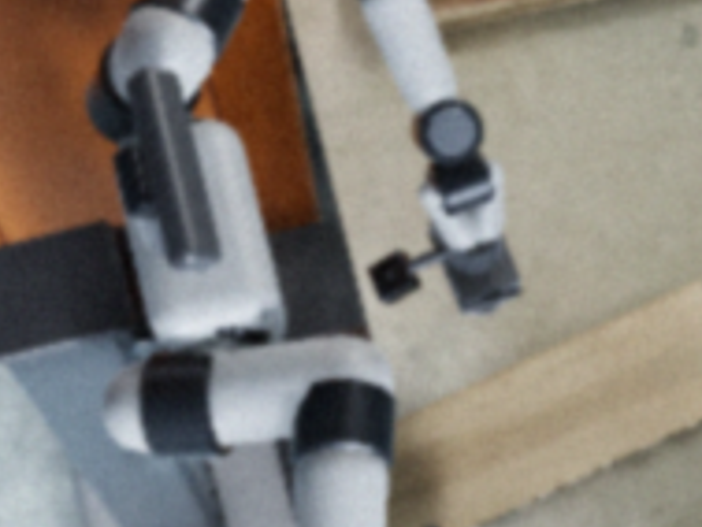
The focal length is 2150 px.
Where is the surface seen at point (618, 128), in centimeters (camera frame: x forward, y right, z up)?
(246.1, 30.7, 15.6)

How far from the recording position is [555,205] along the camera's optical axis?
2.43 m

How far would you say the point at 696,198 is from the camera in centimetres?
242.8

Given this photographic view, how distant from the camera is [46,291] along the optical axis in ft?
6.42

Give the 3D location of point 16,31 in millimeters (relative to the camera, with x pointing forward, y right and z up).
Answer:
(2485, -383, 266)

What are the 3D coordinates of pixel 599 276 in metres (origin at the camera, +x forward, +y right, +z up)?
(2.402, 0.279, -0.015)

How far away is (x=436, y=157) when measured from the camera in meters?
2.06

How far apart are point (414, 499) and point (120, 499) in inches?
14.78

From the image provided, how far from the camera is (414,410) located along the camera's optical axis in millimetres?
2361

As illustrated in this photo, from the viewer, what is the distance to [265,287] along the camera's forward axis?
1870 mm

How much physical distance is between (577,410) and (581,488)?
0.281 feet

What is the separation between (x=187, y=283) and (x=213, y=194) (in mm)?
85

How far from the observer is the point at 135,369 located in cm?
188.3

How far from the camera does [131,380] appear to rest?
6.145 feet

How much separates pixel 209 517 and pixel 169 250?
1.03 metres

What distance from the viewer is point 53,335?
1.94 meters

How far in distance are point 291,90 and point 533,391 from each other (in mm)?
653
